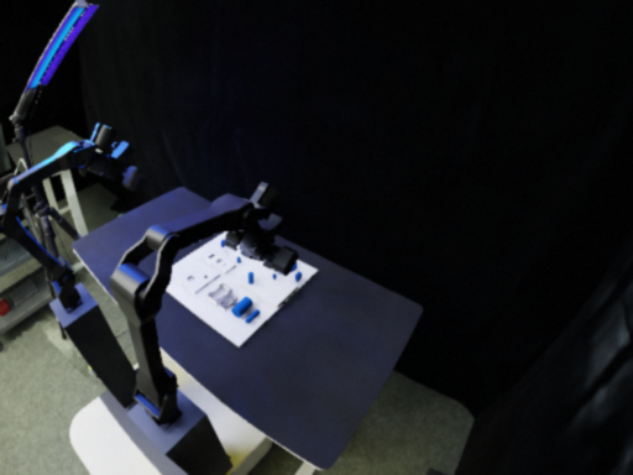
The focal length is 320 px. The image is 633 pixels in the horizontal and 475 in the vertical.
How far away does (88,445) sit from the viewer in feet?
2.799

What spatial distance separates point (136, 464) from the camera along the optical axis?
2.823 ft

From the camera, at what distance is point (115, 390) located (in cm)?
96.2

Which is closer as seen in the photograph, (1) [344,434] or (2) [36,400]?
(1) [344,434]

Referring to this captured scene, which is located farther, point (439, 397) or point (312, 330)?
point (439, 397)

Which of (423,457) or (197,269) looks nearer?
(197,269)

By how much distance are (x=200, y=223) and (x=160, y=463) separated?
3.433ft

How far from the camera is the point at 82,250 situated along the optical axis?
3.185 feet

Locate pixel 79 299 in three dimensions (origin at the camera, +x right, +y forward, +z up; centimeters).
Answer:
(-73.5, 78.5, -19.4)

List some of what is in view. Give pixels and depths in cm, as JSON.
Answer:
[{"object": "light stand", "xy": [69, 20], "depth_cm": 57.2}]

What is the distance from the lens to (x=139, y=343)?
17.86 inches

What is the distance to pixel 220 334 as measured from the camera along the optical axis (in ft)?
2.620

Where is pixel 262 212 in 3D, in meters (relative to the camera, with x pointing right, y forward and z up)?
(-0.108, 0.630, 0.051)

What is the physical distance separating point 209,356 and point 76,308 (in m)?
0.477

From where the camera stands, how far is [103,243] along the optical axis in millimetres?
1022

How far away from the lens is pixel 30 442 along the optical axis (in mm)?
926

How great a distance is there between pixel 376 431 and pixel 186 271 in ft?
3.972

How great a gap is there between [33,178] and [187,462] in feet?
2.610
